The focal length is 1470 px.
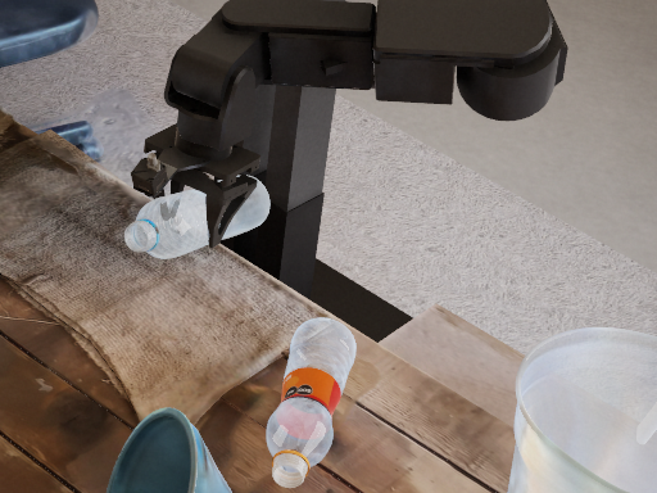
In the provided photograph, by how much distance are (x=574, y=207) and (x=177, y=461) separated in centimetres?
216.2

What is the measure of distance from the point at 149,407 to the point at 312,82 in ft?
1.170

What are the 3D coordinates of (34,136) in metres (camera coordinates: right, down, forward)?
(-0.360, -0.134, 1.801)

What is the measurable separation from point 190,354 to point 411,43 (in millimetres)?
390

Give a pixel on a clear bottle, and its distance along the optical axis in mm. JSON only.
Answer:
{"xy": [172, 233], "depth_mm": 1443}

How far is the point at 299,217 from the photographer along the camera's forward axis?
2.112 metres

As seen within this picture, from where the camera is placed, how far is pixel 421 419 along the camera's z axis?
1467 millimetres

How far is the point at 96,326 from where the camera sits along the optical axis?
1520mm

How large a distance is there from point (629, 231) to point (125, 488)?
7.095 ft

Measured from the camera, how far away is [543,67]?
138.8cm

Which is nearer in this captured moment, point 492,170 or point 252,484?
point 252,484

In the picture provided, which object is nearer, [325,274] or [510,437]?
[510,437]

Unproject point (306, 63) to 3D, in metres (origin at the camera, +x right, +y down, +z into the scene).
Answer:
(-0.022, -0.179, 1.444)

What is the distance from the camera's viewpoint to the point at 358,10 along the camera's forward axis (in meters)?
1.433

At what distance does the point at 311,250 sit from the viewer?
218.0cm

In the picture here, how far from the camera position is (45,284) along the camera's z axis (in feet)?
5.142

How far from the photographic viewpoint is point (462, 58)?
4.534 ft

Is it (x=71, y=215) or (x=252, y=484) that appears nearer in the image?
(x=252, y=484)
